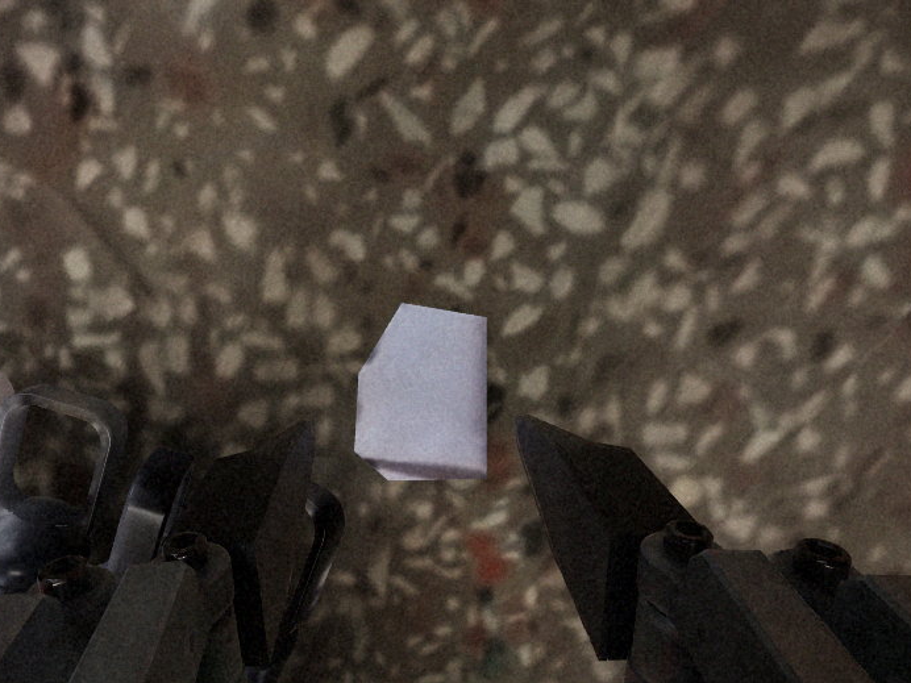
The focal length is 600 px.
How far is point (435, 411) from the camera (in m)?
0.153
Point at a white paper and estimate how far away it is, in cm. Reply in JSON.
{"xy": [446, 430], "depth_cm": 15.4}
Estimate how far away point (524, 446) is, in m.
0.128
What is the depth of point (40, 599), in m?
0.057
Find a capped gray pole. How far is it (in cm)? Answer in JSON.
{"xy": [17, 558], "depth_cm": 14.0}
